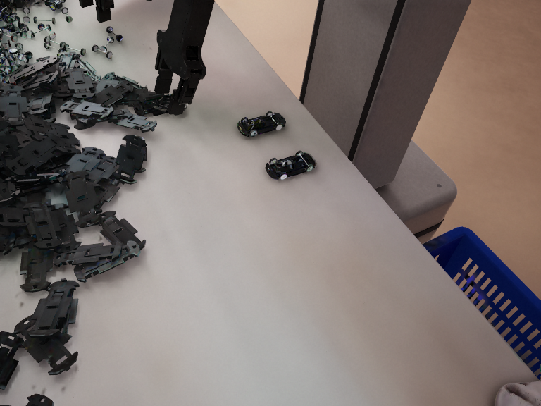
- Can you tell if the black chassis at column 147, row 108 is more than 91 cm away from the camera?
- No
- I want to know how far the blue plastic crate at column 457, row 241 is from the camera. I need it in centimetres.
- 105.3 cm
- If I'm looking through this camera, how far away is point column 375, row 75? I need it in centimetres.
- 92.4 cm
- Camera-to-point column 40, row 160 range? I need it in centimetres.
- 57.7 cm
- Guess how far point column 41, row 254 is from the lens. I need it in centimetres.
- 51.2 cm
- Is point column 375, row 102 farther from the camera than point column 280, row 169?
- Yes
